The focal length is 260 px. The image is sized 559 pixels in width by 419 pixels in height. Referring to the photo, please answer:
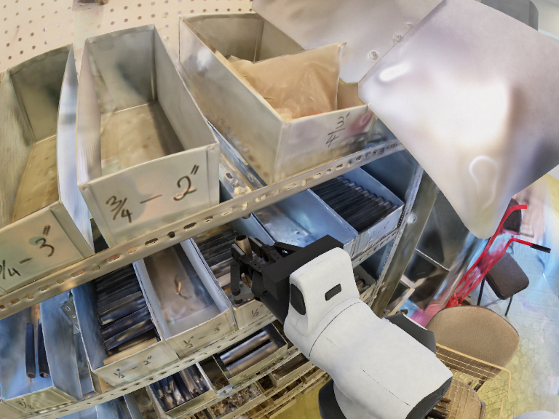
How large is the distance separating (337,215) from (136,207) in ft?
1.291

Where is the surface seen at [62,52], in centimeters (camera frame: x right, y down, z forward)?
(-31.5, -22.9, 23.9)

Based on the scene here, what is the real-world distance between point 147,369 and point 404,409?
0.353 metres

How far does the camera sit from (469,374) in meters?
0.826

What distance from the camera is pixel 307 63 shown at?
249 millimetres

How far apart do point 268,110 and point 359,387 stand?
10.44 inches

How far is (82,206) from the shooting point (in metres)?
0.187

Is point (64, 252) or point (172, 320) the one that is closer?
point (64, 252)

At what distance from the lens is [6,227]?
106mm

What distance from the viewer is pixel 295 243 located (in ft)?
1.832

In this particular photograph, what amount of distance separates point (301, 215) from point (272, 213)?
88mm

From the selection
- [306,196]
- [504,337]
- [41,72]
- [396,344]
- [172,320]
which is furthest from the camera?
[504,337]

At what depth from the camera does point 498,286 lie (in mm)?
1267

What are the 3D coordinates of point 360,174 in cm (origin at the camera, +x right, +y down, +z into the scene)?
(20.6, -9.0, 64.2)

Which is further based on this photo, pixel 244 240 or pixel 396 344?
pixel 244 240

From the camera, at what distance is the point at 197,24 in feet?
1.142

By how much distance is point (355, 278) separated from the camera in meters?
0.763
